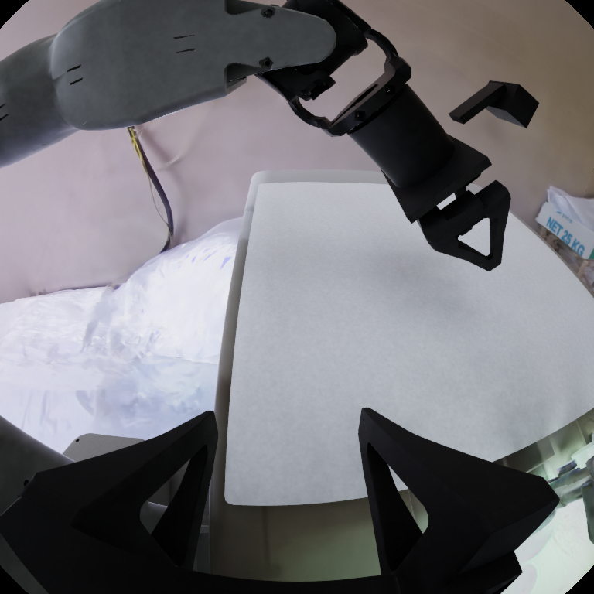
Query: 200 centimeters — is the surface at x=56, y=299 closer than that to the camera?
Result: Yes.
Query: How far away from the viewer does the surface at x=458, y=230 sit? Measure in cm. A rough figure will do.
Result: 15 centimeters.
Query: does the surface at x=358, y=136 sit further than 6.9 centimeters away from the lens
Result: Yes.
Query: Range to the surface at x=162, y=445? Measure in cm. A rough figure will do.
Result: 6 centimeters.
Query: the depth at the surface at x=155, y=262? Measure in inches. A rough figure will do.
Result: 44 inches.
